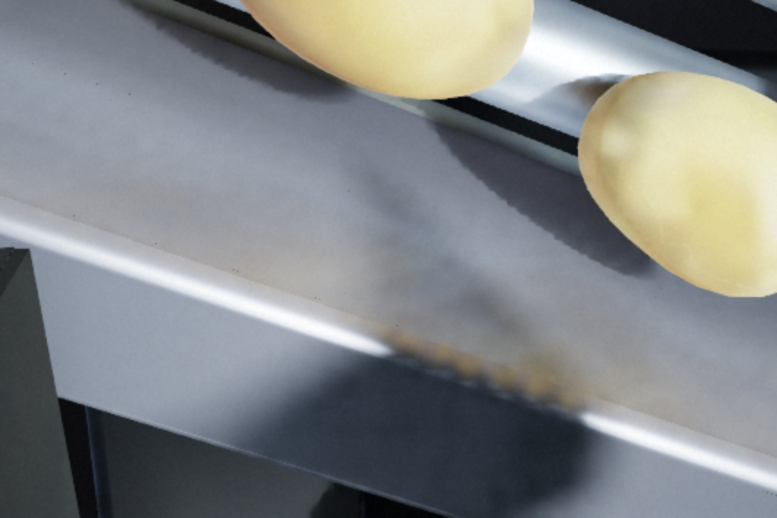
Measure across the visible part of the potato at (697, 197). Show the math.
Actual size ≈ 3.1 cm
Edge pixels: (697, 73), (697, 286)
Size in the image = 286 - 73 = 213 px
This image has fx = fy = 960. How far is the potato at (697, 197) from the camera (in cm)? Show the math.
Depth = focal length * actual size / size in the image = 960 * 3.1 / 213 = 14.0 cm
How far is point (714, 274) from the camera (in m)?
0.137
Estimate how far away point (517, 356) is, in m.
0.127
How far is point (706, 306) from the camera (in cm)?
16.4
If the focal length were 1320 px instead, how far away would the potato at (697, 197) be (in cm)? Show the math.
Depth = focal length * actual size / size in the image = 1320 * 3.1 / 213 = 19.2 cm
